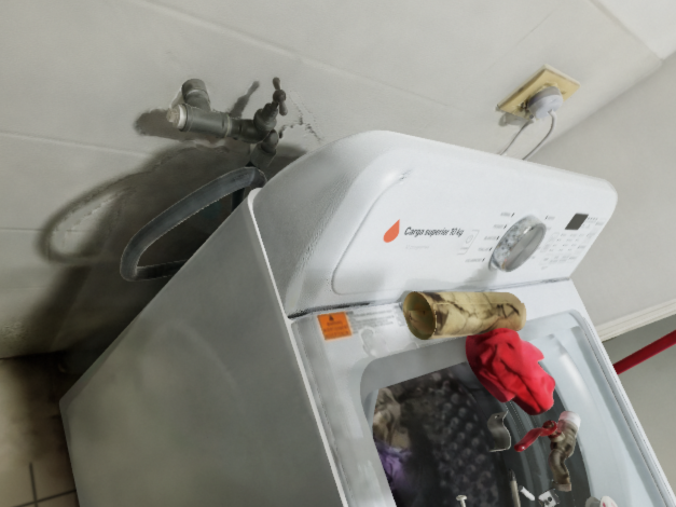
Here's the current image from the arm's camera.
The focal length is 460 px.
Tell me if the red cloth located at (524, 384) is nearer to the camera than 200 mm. No.
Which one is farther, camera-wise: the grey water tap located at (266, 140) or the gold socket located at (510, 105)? The gold socket.
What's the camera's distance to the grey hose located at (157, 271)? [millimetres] 595 mm.
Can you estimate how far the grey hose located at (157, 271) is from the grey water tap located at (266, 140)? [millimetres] 223 mm.
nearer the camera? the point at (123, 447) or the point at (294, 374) The point at (294, 374).
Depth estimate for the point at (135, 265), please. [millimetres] 508 mm.
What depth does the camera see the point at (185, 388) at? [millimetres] 544 mm.
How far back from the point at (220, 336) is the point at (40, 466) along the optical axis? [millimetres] 455 mm.
